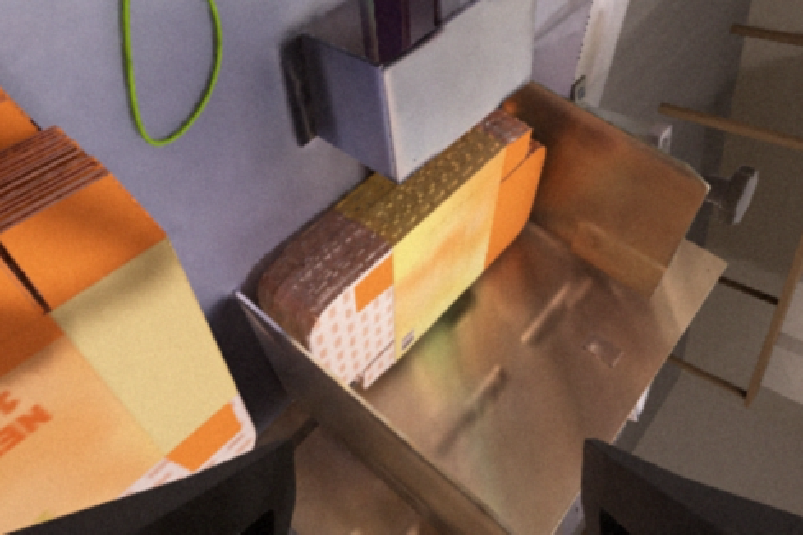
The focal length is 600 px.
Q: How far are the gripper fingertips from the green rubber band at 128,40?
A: approx. 14.1 cm
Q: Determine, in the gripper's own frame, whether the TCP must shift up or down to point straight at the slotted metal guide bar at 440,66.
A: up
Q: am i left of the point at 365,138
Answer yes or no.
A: no
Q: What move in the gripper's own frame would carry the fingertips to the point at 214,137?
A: left: 8.1 cm, up: 6.1 cm and forward: 10.7 cm
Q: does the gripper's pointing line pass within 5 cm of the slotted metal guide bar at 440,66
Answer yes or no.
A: no
